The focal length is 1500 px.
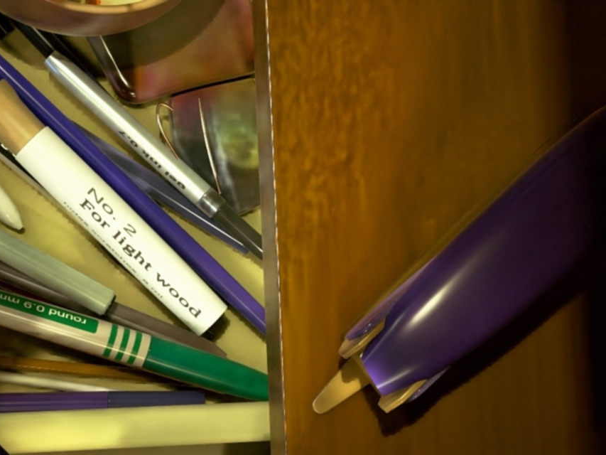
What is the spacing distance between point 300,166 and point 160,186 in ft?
0.37

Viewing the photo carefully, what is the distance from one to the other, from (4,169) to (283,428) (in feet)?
0.55

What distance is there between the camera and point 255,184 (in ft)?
1.86

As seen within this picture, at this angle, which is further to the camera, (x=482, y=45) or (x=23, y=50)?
(x=23, y=50)

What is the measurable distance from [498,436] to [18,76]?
0.22m

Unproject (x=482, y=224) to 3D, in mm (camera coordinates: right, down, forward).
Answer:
(51, -1, 429)

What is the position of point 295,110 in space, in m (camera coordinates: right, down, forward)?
(-0.002, -0.036, 0.460)

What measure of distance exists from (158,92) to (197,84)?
0.01 m

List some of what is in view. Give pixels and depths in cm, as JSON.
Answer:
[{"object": "white marker", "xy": [198, 308], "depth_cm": 53.7}, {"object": "silver pen", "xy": [80, 86], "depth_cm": 54.6}]

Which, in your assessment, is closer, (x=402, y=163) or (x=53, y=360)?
(x=402, y=163)

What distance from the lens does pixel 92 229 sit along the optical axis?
535mm

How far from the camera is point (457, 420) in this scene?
0.46 meters

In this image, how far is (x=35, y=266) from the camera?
522mm

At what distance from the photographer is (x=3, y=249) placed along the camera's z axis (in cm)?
52.1

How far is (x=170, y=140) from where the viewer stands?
0.57m

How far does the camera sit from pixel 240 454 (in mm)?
544

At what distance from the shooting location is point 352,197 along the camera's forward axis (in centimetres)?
46.1

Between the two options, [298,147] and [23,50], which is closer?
[298,147]
